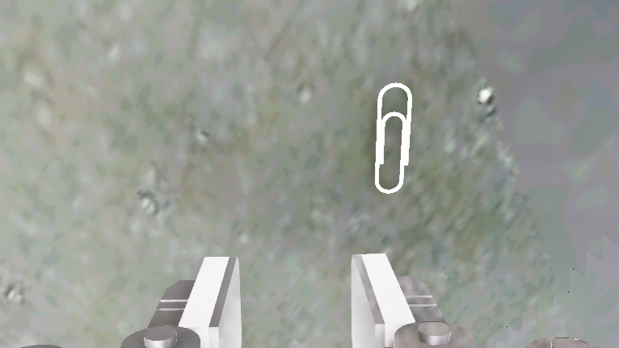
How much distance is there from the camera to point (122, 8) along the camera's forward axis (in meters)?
0.16

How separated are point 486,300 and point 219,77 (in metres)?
0.09

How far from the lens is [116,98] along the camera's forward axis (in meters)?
0.17

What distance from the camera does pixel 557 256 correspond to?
0.19 meters

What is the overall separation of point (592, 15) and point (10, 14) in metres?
0.13

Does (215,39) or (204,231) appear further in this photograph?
(204,231)

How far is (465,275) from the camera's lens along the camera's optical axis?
0.637ft

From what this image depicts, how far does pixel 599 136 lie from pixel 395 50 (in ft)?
0.17

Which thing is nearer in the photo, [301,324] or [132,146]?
[132,146]

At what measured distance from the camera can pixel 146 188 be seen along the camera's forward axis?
179 mm

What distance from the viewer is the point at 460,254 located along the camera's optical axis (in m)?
0.19

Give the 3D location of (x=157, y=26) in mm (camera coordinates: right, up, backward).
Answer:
(-33, 32, -160)

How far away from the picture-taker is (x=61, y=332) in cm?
19.9

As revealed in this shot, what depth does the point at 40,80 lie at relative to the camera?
165 millimetres

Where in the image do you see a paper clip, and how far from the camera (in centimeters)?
(378,158), 17.5 centimeters

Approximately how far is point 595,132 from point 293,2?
77mm

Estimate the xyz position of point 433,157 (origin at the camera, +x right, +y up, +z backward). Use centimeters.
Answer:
(2.9, 0.4, -17.8)

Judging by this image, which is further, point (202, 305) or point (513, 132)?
point (513, 132)
